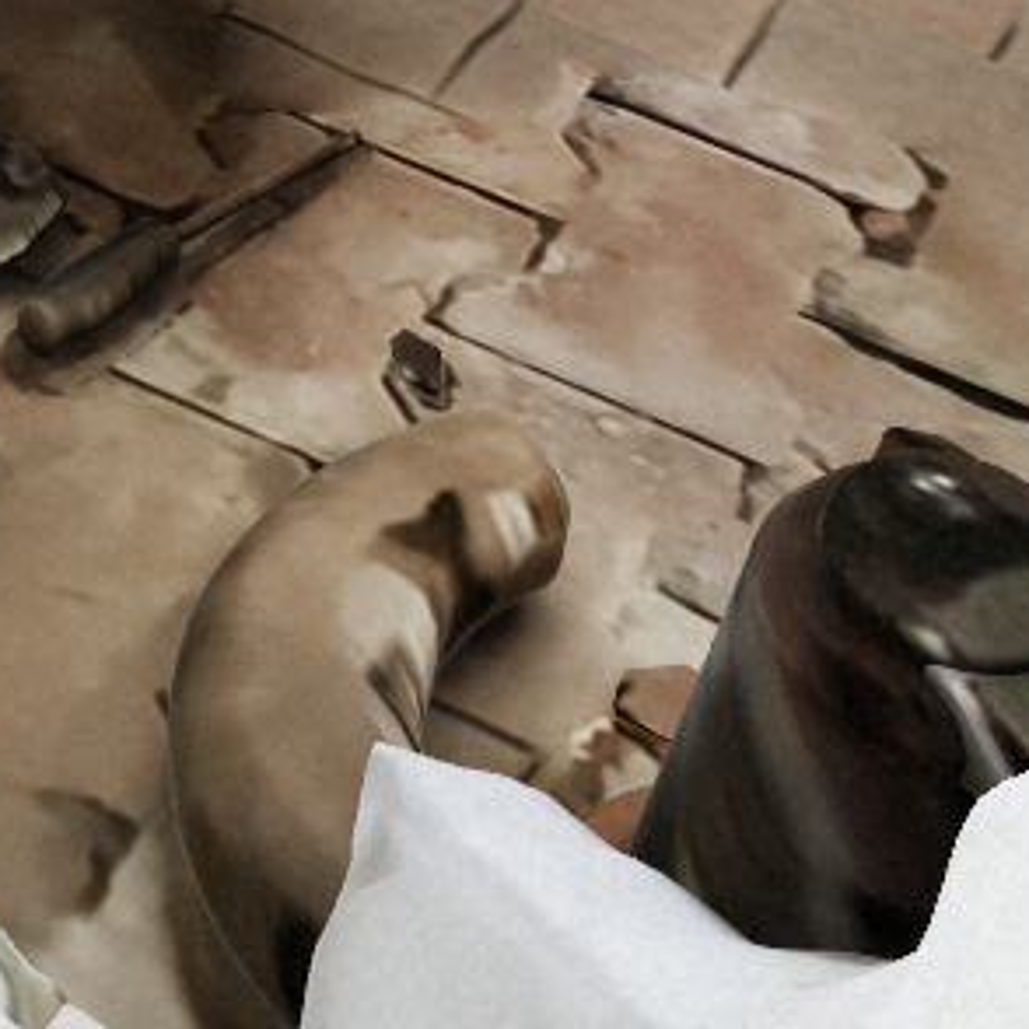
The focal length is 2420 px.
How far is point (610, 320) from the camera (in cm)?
110.2
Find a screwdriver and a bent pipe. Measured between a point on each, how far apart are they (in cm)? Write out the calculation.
Screwdriver: at (57, 302), depth ≈ 101.5 cm
Bent pipe: at (302, 708), depth ≈ 82.9 cm
Difference in the image plane ≈ 18.1 cm
Depth difference = 101.5 − 82.9 = 18.6 cm
Straight-line distance = √(difference in the image plane² + depth difference²) = √(18.1² + 18.6²) = 26.0 cm
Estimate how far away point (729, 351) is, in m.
1.099
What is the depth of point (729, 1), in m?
1.295
